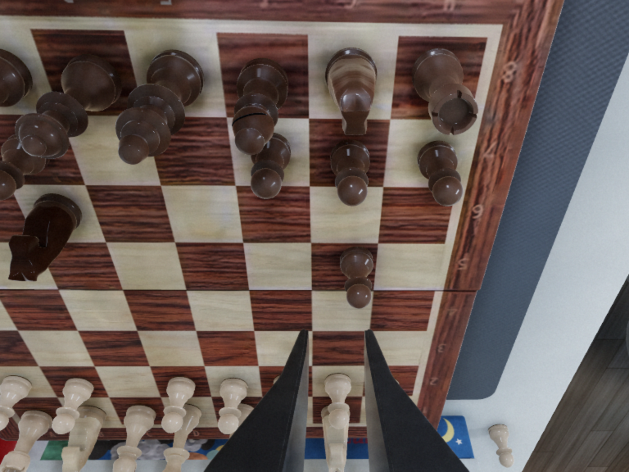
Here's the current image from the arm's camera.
Prompt: Tell me how far into the scene the dark brown pawn at pixel x=359, y=287 sits, measured from the camera. (Unit: millimeters) Answer in a sentence.
Response: It's 206 millimeters away.

Prompt: Which has the larger distance to the camera, the white pawn at pixel x=230, y=385 or the dark brown chess queen at pixel x=80, y=85? Answer in a sentence.
Response: The white pawn is more distant.

Prompt: Does the gap between the lens and the dark brown rook at pixel x=432, y=70 exceed 210 millimeters?
Response: No

